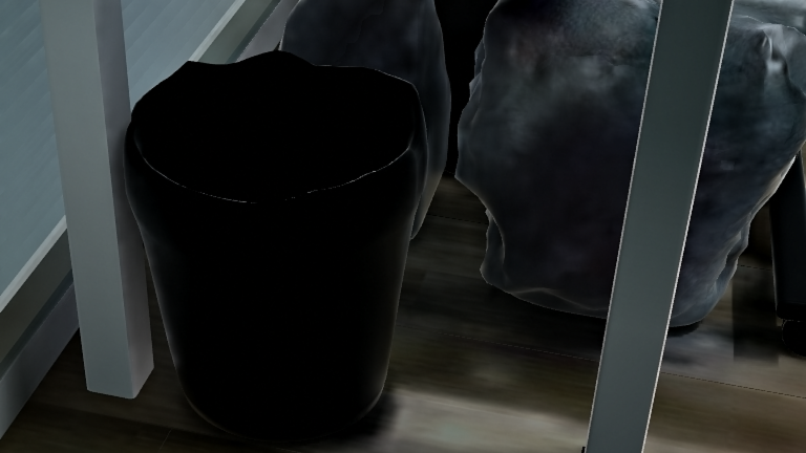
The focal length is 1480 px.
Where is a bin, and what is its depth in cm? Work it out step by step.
Position in the image: (322, 169)
Opposite edges: (223, 430), (294, 55)
Span in the image = sqrt((294 - 223)**2 + (430 - 55)**2) = 382 px
Physical span ~ 33.8 cm
Distance from the camera = focal length * physical span / span in the image = 1480 * 33.8 / 382 = 131.0 cm
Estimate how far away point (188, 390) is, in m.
1.317
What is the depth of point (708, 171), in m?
1.295
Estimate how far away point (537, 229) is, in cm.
137.7
